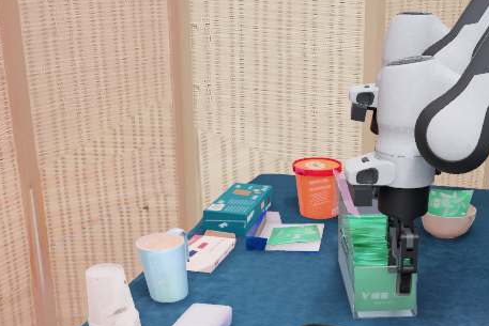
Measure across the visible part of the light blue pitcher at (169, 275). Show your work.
Real span ≈ 12.2 cm
Edge pixels: (159, 233), (176, 301)
Span in pixels = √((176 − 159)² + (301 − 233)²) = 70 px
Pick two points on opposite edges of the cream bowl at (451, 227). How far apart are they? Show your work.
Real span ≈ 10.4 cm
Edge pixels: (424, 228), (474, 218)
Span in pixels = √((474 − 424)² + (228 − 218)²) = 51 px
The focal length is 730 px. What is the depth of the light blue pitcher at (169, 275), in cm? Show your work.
Distance from the camera = focal length × real span / span in pixels = 730 × 12.2 / 70 = 127.2 cm
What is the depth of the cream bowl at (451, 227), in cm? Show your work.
Distance from the camera = focal length × real span / span in pixels = 730 × 10.4 / 51 = 148.9 cm
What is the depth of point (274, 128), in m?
2.093
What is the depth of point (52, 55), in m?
1.783
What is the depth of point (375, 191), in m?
1.338
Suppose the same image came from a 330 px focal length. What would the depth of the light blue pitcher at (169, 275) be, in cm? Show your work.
Distance from the camera = focal length × real span / span in pixels = 330 × 12.2 / 70 = 57.5 cm
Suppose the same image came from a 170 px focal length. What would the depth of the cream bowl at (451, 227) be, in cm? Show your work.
Distance from the camera = focal length × real span / span in pixels = 170 × 10.4 / 51 = 34.7 cm
